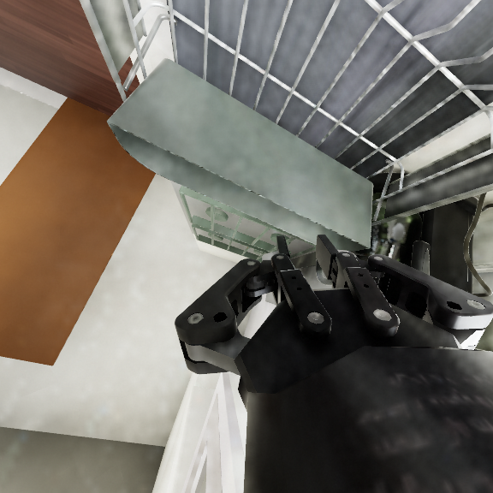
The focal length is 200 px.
- What gripper opening do I need for the cutlery caddy @ (169, 107)?
- 11.8 centimeters
- Tell me how far into the scene the cutlery caddy @ (169, 107) sits, measured from the camera.
- 19.9 centimeters
- how big is the cutlery caddy @ (169, 107) lengthwise
- 30.3 centimeters
